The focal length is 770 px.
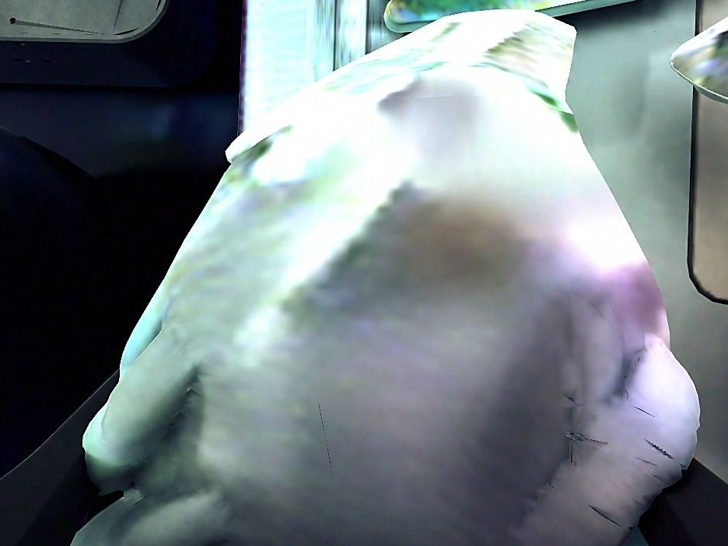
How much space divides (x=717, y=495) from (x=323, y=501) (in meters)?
0.053

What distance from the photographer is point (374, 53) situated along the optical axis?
0.143 meters

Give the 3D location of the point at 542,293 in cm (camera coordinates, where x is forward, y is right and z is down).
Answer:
(10.8, 2.5, 0.3)

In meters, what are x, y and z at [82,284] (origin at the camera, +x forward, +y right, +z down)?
(0.613, -0.222, 0.009)

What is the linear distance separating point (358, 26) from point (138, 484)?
0.476ft

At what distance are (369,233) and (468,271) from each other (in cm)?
1.5

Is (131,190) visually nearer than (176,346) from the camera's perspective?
No

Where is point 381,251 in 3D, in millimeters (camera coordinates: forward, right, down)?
(109, 2, -3)

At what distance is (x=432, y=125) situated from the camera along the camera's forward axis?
0.112 m

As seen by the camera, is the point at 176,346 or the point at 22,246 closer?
the point at 176,346

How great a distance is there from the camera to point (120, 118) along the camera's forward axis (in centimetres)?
91.8

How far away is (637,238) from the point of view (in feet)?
0.719

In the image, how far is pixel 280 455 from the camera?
0.112 meters

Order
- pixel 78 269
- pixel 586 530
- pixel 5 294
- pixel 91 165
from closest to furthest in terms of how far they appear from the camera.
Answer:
pixel 586 530
pixel 5 294
pixel 78 269
pixel 91 165

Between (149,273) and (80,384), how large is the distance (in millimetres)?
294

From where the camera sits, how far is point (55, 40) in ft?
2.203

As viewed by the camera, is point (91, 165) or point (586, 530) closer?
point (586, 530)

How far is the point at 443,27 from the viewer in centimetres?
14.5

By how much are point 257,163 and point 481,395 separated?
1.91 inches

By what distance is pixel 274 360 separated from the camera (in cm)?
10.9

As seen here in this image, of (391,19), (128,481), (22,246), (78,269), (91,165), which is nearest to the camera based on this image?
(128,481)

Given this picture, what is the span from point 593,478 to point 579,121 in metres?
0.141

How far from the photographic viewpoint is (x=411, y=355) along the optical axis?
0.109m
